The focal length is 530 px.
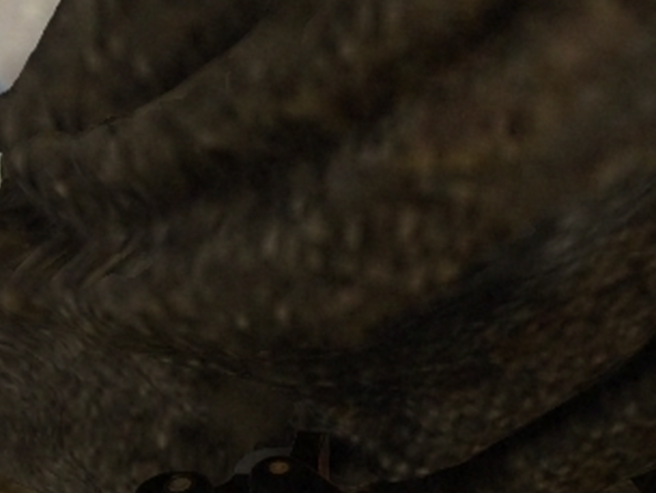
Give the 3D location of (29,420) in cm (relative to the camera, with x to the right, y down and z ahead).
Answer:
(-10.1, 6.2, 19.2)

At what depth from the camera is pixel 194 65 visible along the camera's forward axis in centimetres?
9.8

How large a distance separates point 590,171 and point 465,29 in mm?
26

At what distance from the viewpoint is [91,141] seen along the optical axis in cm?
9.8

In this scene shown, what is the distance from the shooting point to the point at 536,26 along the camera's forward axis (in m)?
0.073

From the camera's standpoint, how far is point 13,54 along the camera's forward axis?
0.119m

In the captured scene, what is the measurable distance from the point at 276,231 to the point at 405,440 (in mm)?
62

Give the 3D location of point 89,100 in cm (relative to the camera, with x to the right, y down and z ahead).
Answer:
(-4.1, -2.4, 10.5)

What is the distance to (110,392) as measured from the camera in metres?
0.163

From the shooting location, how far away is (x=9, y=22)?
4.60 inches

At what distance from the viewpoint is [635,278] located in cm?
9.3

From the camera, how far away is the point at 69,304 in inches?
3.89

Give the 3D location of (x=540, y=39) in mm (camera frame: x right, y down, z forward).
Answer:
(29, -26, 71)

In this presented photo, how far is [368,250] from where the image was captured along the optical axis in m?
0.075

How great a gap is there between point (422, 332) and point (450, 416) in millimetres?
28

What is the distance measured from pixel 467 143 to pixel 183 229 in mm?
49
